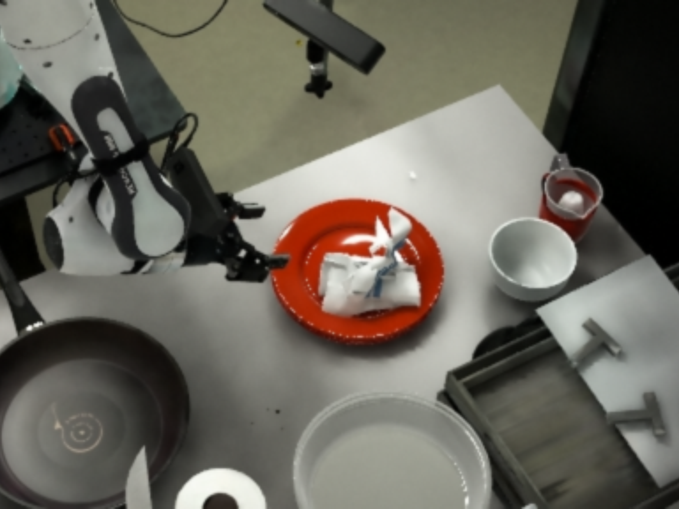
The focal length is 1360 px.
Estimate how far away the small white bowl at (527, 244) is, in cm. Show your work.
True span ≈ 13.4 cm
Opposite edges: (488, 258), (576, 258)
Span in pixels = 576 - 488 = 88 px
Depth = focal length × true span / span in pixels = 1360 × 13.4 / 88 = 207.1 cm
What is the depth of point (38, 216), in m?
3.33
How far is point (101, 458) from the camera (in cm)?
190.1
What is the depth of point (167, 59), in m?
3.63
